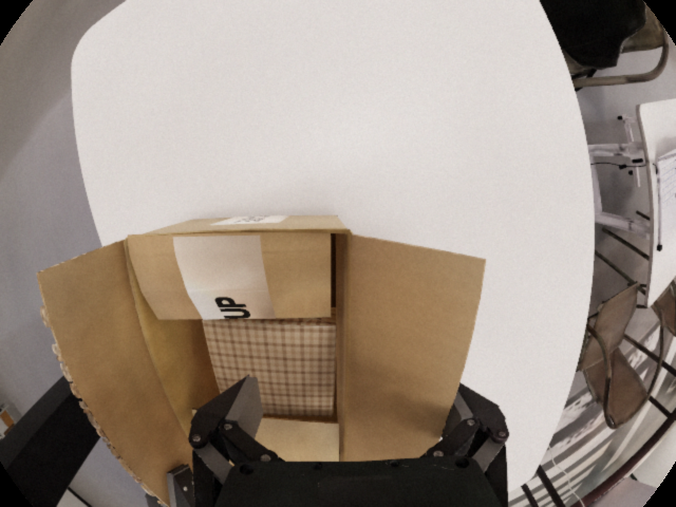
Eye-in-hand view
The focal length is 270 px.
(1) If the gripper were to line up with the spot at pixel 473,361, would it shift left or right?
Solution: Right for the spot at pixel 473,361.
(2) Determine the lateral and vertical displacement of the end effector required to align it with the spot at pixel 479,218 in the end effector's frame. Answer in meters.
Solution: It's 0.133 m right and 0.098 m up in the gripper's frame.
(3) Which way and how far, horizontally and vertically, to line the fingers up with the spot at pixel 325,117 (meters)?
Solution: Just 0.016 m left and 0.183 m up.
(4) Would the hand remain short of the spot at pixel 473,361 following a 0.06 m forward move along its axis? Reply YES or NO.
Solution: YES
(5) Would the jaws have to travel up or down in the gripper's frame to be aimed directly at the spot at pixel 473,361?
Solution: In the tool frame, the vertical direction toward the spot at pixel 473,361 is down.
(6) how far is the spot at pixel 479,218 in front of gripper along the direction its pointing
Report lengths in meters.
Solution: 0.102 m.
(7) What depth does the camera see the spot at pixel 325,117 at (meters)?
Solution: Maybe 0.214 m.
